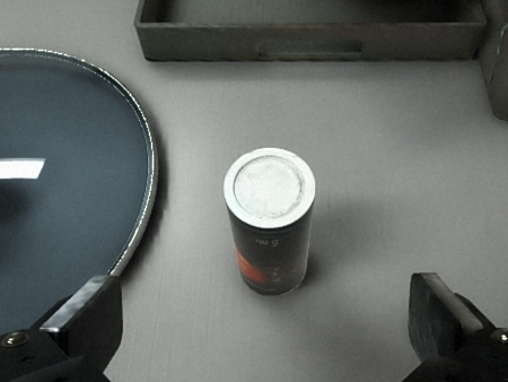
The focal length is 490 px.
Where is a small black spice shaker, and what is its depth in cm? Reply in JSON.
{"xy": [289, 255], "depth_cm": 23.4}
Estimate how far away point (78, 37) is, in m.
0.402
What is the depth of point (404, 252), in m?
0.293
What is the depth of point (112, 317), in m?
0.136
